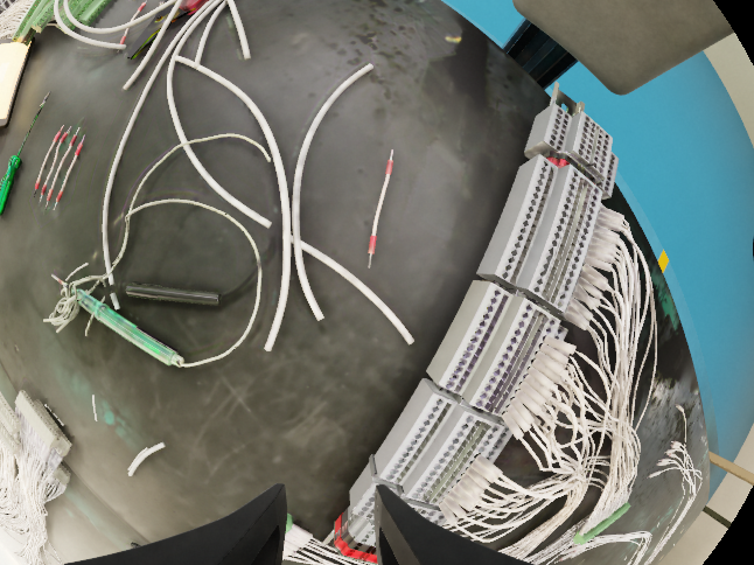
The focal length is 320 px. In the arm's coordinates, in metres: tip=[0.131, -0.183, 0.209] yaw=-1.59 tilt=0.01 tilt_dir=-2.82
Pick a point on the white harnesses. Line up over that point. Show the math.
White harnesses: at (50, 465)
Going straight down, the gripper lands at: (334, 377)
Offset right in the picture ≈ -0.280 m
Offset up in the picture ≈ -0.115 m
Picture right, in the arm's axes = (cos(yaw), sin(yaw)) = (cos(-1.59), sin(-1.59)) = (-0.019, -1.000)
Picture up, in the arm's axes = (-sin(yaw), cos(yaw)) = (1.000, -0.019)
Move = offset right × picture right + offset up × picture up = -0.280 × (-0.019, -1.000) + (-0.115) × (1.000, -0.019) = (-0.110, 0.282) m
Goal = tip + move = (0.131, -0.183) + (-0.110, 0.282) = (0.021, 0.099) m
Length of the move = √((-0.110)² + 0.282²) = 0.303 m
Already lined up (within 0.02 m)? 0.303 ≥ 0.02, so no
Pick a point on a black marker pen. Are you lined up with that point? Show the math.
Black marker pen: at (173, 295)
Going straight down, the gripper lands at: (334, 377)
Offset right in the picture ≈ -0.110 m
Offset up in the picture ≈ 0.056 m
Picture right, in the arm's axes = (cos(yaw), sin(yaw)) = (cos(-1.59), sin(-1.59)) = (-0.019, -1.000)
Picture up, in the arm's axes = (-sin(yaw), cos(yaw)) = (1.000, -0.019)
Move = offset right × picture right + offset up × picture up = -0.110 × (-0.019, -1.000) + 0.056 × (1.000, -0.019) = (0.058, 0.109) m
Goal = tip + move = (0.131, -0.183) + (0.058, 0.109) = (0.189, -0.074) m
Length of the move = √(0.058² + 0.109²) = 0.123 m
Lined up (within 0.02 m)? 0.123 ≥ 0.02, so no
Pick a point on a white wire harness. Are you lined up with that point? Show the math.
White wire harness: at (26, 410)
Going straight down, the gripper lands at: (334, 377)
Offset right in the picture ≈ -0.292 m
Offset up in the picture ≈ -0.057 m
Picture right, in the arm's axes = (cos(yaw), sin(yaw)) = (cos(-1.59), sin(-1.59)) = (-0.019, -1.000)
Picture up, in the arm's axes = (-sin(yaw), cos(yaw)) = (1.000, -0.019)
Move = offset right × picture right + offset up × picture up = -0.292 × (-0.019, -1.000) + (-0.057) × (1.000, -0.019) = (-0.051, 0.293) m
Goal = tip + move = (0.131, -0.183) + (-0.051, 0.293) = (0.080, 0.110) m
Length of the move = √((-0.051)² + 0.293²) = 0.297 m
Lined up (within 0.02 m)? 0.297 ≥ 0.02, so no
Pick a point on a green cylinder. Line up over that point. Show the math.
Green cylinder: at (111, 318)
Going straight down, the gripper lands at: (334, 377)
Offset right in the picture ≈ -0.167 m
Offset up in the picture ≈ 0.039 m
Picture right, in the arm's axes = (cos(yaw), sin(yaw)) = (cos(-1.59), sin(-1.59)) = (-0.019, -1.000)
Picture up, in the arm's axes = (-sin(yaw), cos(yaw)) = (1.000, -0.019)
Move = offset right × picture right + offset up × picture up = -0.167 × (-0.019, -1.000) + 0.039 × (1.000, -0.019) = (0.042, 0.166) m
Goal = tip + move = (0.131, -0.183) + (0.042, 0.166) = (0.173, -0.017) m
Length of the move = √(0.042² + 0.166²) = 0.171 m
Already lined up (within 0.02 m)? 0.171 ≥ 0.02, so no
